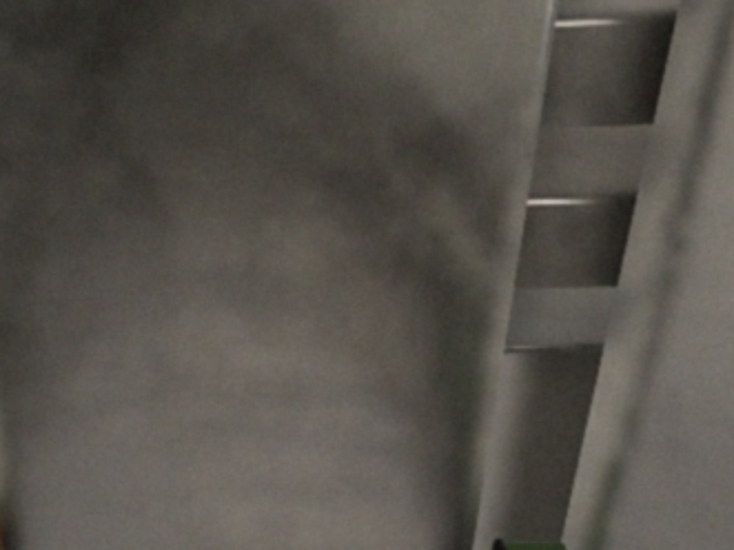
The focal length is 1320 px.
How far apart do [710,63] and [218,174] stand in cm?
4.4

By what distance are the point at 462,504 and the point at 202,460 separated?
30 mm

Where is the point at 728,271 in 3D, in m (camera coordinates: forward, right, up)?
(0.133, 0.035, 0.000)

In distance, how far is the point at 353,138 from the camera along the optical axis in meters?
0.118

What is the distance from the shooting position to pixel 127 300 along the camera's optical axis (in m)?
0.126

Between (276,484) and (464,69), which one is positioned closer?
(464,69)

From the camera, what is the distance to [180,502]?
0.144 m

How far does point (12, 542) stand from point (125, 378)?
1.12 inches

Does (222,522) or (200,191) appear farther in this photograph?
(222,522)

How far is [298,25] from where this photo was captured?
0.110 m

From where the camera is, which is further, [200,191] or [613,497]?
[613,497]

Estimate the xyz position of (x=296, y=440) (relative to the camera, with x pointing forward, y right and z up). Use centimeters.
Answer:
(14.0, -0.8, -1.8)

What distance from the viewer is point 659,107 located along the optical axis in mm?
128

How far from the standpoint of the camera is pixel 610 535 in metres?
0.156

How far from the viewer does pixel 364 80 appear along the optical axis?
11.5 cm

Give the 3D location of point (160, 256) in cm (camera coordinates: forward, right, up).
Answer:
(12.3, -1.9, 0.2)

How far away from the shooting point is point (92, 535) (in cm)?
14.6

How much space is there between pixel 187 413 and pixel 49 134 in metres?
0.036

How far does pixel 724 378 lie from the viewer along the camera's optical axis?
0.142 metres

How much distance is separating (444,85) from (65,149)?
0.034 m

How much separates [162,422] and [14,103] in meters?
0.040
